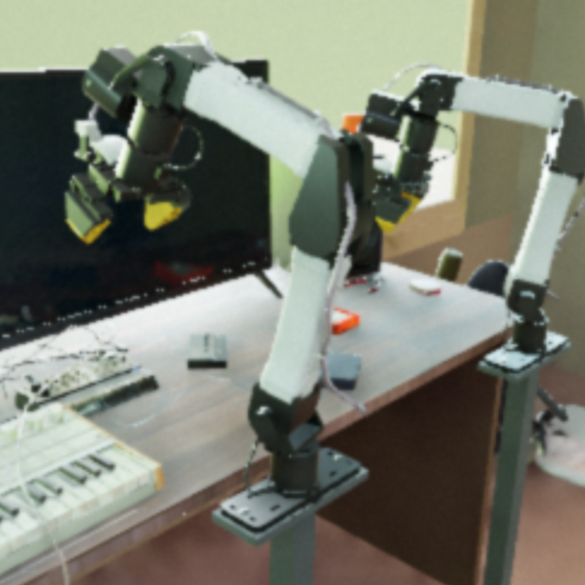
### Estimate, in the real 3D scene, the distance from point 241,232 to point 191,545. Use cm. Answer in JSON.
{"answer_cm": 94}

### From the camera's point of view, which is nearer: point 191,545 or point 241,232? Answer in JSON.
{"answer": "point 241,232"}

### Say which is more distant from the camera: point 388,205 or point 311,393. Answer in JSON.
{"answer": "point 388,205"}

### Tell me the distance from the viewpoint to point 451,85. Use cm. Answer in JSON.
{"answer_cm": 136}

